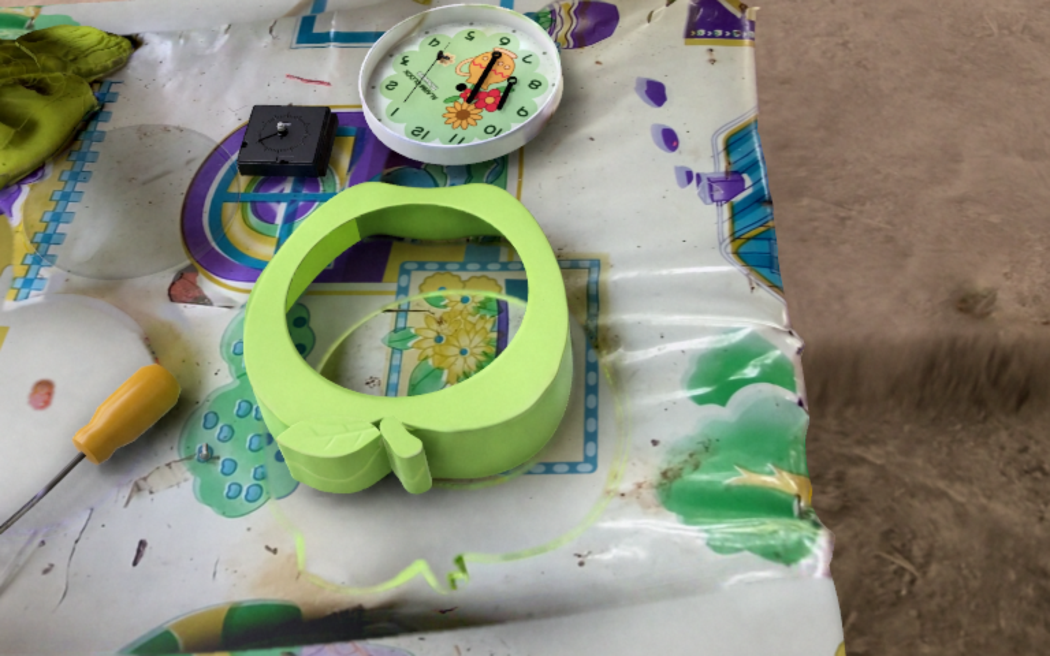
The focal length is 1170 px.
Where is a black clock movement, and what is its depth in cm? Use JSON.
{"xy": [287, 146], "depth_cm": 67.7}
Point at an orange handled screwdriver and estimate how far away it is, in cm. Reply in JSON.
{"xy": [93, 440], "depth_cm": 55.0}
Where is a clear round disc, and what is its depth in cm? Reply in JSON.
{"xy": [141, 190], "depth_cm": 67.6}
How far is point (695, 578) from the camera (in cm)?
51.3
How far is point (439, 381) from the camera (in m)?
0.590
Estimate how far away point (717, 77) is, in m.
0.697
